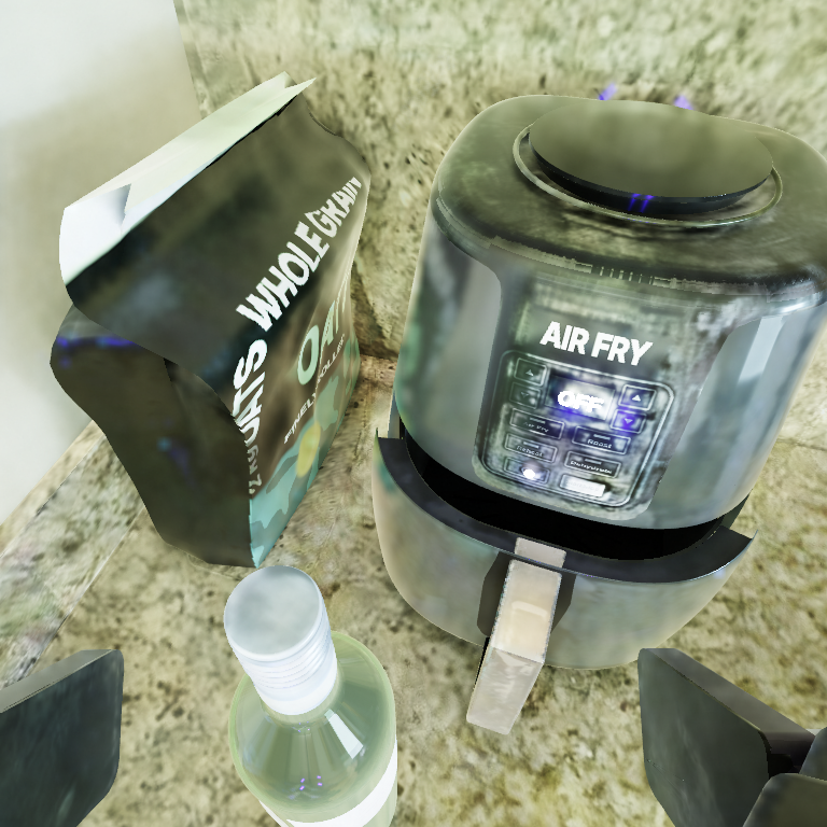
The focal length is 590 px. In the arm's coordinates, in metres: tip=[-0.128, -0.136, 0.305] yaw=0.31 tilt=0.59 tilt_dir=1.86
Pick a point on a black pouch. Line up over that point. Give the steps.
Black pouch: pixel (208, 410)
Going straight down, the gripper lands: below the picture
Gap right in the picture ≈ -0.132 m
Gap up in the picture ≈ 0.237 m
Picture right, in the arm's axes = (cos(yaw), sin(yaw)) = (cos(0.31), sin(0.31)) = (0.952, 0.305)
Picture up, in the arm's axes = (-sin(yaw), cos(yaw)) = (-0.305, 0.952)
Move = gap right * picture right + gap up * picture up = -0.132 * (0.952, 0.305) + 0.237 * (-0.305, 0.952) = (-0.198, 0.185) m
Goal = tip + move = (-0.128, -0.136) + (-0.198, 0.185) = (-0.326, 0.049) m
Distance to move = sqrt((-0.198)^2 + 0.185^2) = 0.271 m
Lined up to begin with (within 0.02 m)? 0.271 >= 0.02, so no
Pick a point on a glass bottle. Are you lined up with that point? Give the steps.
Glass bottle: pixel (320, 737)
Going straight down, the gripper lands: below the picture
Gap right in the picture ≈ -0.028 m
Gap up in the picture ≈ 0.024 m
Picture right, in the arm's axes = (cos(yaw), sin(yaw)) = (cos(0.31), sin(0.31)) = (0.952, 0.305)
Picture up, in the arm's axes = (-sin(yaw), cos(yaw)) = (-0.305, 0.952)
Move = gap right * picture right + gap up * picture up = -0.028 * (0.952, 0.305) + 0.024 * (-0.305, 0.952) = (-0.034, 0.014) m
Goal = tip + move = (-0.128, -0.136) + (-0.034, 0.014) = (-0.162, -0.122) m
Distance to move = sqrt((-0.034)^2 + 0.014^2) = 0.037 m
Lined up (within 0.02 m)? 0.037 >= 0.02, so no
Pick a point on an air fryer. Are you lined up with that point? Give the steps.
Air fryer: pixel (571, 239)
Going straight down, the gripper lands: below the picture
Gap right in the picture ≈ 0.082 m
Gap up in the picture ≈ 0.215 m
Picture right, in the arm's axes = (cos(yaw), sin(yaw)) = (cos(0.31), sin(0.31)) = (0.952, 0.305)
Picture up, in the arm's axes = (-sin(yaw), cos(yaw)) = (-0.305, 0.952)
Move = gap right * picture right + gap up * picture up = 0.082 * (0.952, 0.305) + 0.215 * (-0.305, 0.952) = (0.012, 0.230) m
Goal = tip + move = (-0.128, -0.136) + (0.012, 0.230) = (-0.116, 0.094) m
Distance to move = sqrt(0.012^2 + 0.230^2) = 0.230 m
Lined up (within 0.02 m)? 0.230 >= 0.02, so no
